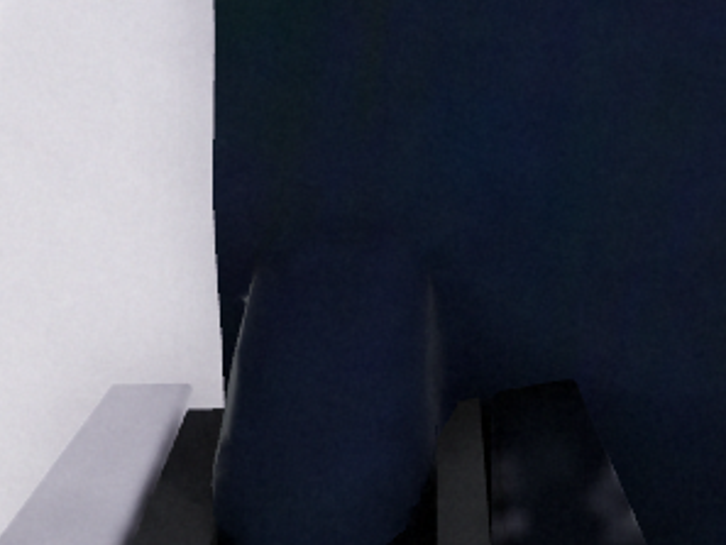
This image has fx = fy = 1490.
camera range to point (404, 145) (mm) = 67
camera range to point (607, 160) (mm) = 68
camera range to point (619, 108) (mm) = 68
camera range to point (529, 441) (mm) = 64
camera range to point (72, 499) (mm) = 60
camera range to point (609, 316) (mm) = 70
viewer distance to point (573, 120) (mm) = 68
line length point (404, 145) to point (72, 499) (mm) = 21
